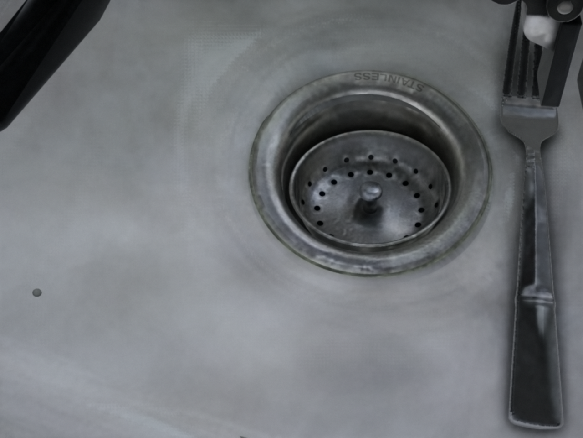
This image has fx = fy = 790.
Q: What's the distance to the fork at (534, 350) from the camera position? Tell me briefly.
A: Roughly 32 cm from the viewpoint.
Q: which one closer to camera, point (540, 434) or point (115, 13)? Answer in a sentence.
A: That's point (540, 434).
Q: How much more remote from the camera is point (109, 107) than point (11, 82)? Tell me briefly.
A: About 30 cm further away.
